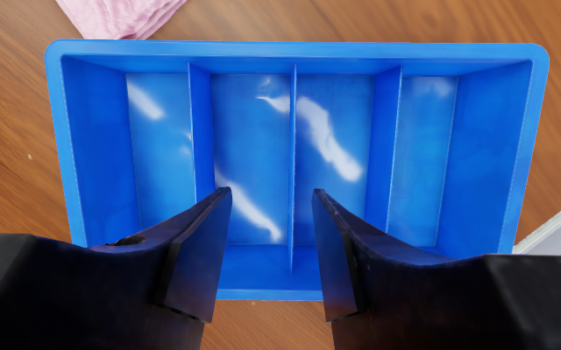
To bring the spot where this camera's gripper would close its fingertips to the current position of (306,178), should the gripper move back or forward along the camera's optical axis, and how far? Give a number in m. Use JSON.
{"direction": "forward", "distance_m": 0.146}

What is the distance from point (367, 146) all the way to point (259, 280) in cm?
16.9

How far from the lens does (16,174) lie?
11.48 inches

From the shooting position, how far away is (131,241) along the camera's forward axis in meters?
0.08

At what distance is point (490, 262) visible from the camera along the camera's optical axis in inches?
1.29

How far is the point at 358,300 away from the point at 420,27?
0.28 metres

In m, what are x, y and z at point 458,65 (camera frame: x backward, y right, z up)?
(-0.208, 0.137, 0.085)

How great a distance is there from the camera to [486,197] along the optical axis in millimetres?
227

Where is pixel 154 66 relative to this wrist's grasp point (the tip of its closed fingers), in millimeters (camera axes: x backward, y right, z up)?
(-86, -101, 97)

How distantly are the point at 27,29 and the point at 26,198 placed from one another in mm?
174

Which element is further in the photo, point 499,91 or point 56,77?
point 499,91

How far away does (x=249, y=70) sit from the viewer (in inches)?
9.63

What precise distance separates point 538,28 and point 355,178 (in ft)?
0.74

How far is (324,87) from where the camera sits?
26.8 cm

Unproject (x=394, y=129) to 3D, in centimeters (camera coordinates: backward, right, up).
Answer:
(-22.1, 9.3, 3.8)

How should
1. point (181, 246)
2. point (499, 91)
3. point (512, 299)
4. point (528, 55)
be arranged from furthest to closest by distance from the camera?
1. point (499, 91)
2. point (528, 55)
3. point (181, 246)
4. point (512, 299)

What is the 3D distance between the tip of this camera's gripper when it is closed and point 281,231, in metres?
0.17

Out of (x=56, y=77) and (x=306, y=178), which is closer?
(x=56, y=77)

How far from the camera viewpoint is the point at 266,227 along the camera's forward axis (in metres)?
0.30

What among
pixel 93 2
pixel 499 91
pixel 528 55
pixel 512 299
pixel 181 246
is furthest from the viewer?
pixel 93 2

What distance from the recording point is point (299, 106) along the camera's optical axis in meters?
0.27

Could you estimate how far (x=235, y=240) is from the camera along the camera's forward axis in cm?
30.1

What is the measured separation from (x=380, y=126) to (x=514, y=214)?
12.3cm

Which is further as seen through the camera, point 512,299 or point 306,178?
point 306,178

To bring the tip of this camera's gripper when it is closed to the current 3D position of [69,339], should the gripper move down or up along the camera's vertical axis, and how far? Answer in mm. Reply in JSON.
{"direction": "down", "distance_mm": 18}

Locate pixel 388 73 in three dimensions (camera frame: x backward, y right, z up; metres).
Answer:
(-0.231, 0.092, 0.087)

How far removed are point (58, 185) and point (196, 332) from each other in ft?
0.94
